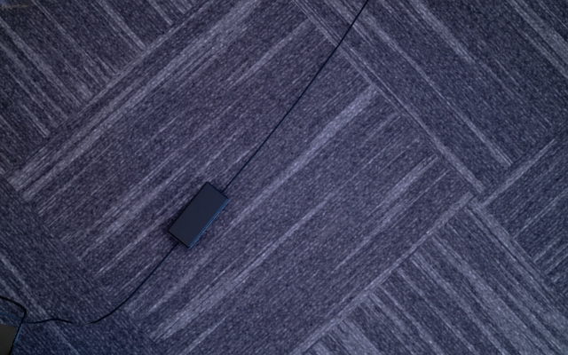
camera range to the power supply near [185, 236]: 353 centimetres.
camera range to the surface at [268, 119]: 360 centimetres.
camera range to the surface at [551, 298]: 358 centimetres.
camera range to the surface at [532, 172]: 361 centimetres.
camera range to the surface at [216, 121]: 360 centimetres.
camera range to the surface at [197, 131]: 359 centimetres.
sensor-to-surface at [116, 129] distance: 358 centimetres.
